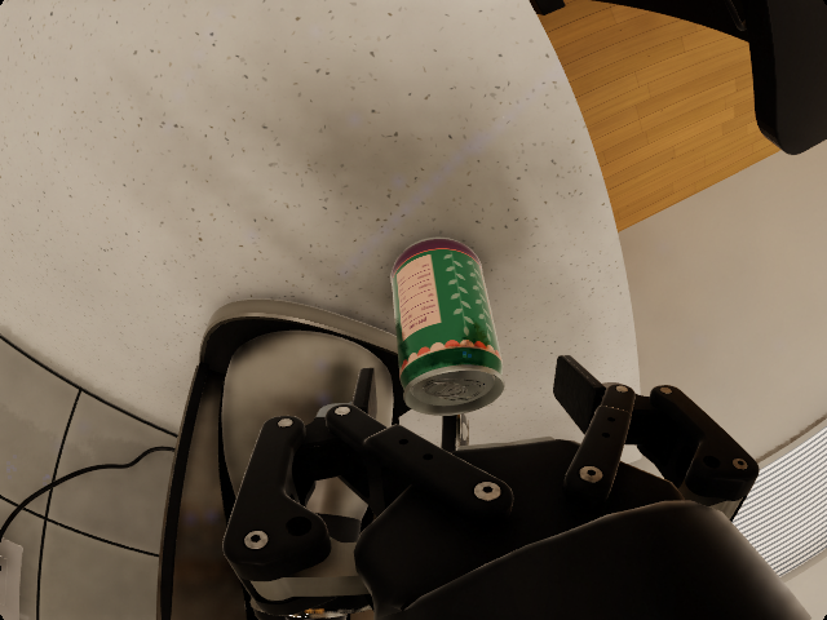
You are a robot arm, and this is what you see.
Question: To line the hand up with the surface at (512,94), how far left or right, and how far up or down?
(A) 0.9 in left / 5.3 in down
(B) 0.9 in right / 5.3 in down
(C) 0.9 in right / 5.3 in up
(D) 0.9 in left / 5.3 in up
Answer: (C)

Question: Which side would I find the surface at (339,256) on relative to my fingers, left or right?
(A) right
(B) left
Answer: (B)

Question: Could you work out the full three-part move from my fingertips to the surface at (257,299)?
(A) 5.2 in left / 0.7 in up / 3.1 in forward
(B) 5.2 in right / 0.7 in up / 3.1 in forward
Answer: (A)

